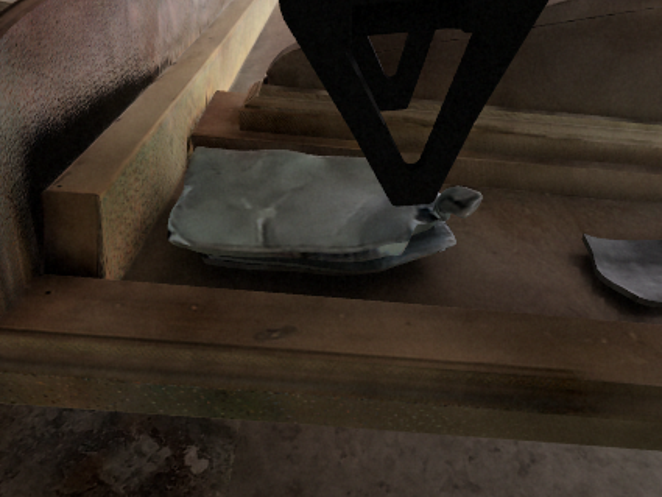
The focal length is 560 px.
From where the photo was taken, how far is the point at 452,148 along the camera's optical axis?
174mm

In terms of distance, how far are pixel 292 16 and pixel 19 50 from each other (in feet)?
0.312

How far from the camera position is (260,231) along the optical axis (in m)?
0.226

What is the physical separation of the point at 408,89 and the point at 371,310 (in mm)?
119

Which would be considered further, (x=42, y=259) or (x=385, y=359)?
(x=42, y=259)

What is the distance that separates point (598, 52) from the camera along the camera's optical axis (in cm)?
29.6

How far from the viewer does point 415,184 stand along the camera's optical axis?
0.602 feet

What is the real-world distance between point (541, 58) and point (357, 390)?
220mm

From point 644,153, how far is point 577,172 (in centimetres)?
4.2

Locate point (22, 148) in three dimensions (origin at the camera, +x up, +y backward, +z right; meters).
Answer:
(0.032, -0.182, -0.099)

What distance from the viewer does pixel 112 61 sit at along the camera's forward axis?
9.74 inches

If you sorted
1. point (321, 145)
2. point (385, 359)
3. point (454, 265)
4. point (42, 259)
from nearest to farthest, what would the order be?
point (385, 359)
point (42, 259)
point (454, 265)
point (321, 145)

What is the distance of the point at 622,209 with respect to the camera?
308 millimetres

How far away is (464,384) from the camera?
0.175 meters

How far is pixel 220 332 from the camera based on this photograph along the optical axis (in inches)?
7.05

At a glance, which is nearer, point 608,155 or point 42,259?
point 42,259

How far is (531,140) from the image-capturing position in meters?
0.311

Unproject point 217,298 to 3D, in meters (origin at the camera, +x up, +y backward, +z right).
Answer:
(-0.017, -0.193, -0.039)

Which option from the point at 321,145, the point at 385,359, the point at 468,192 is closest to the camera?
the point at 385,359

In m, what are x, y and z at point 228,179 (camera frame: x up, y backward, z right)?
(0.031, -0.252, -0.046)

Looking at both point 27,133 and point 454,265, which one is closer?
point 27,133

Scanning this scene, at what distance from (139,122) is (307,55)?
5.24 inches

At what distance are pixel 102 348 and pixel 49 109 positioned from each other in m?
0.087
